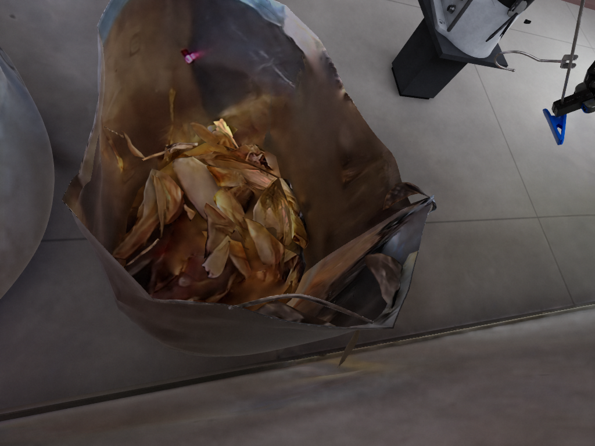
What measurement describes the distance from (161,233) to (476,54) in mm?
771

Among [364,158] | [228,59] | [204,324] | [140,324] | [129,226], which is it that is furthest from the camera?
[129,226]

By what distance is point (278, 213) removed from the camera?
0.49 meters

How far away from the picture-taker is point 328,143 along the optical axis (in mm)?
390

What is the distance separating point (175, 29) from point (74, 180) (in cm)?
27.7

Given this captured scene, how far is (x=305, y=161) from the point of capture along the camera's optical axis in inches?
18.05

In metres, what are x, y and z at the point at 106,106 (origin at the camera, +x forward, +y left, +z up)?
(0.342, 0.205, 0.124)

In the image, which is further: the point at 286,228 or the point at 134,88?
the point at 286,228

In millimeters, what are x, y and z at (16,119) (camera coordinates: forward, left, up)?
(331, 291, 107)

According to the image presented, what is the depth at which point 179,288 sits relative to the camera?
16.86 inches

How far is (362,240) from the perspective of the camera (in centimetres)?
35.3

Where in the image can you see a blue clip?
[558,121]

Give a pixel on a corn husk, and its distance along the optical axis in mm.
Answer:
(272, 209), 493 mm

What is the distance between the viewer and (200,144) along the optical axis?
1.766 feet

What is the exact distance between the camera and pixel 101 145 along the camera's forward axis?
34.0 centimetres

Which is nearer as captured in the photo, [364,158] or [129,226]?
[364,158]

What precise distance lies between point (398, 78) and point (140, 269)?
2.747 ft

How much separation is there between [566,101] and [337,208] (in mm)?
331

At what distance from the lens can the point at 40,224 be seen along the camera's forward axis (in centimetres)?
42.5
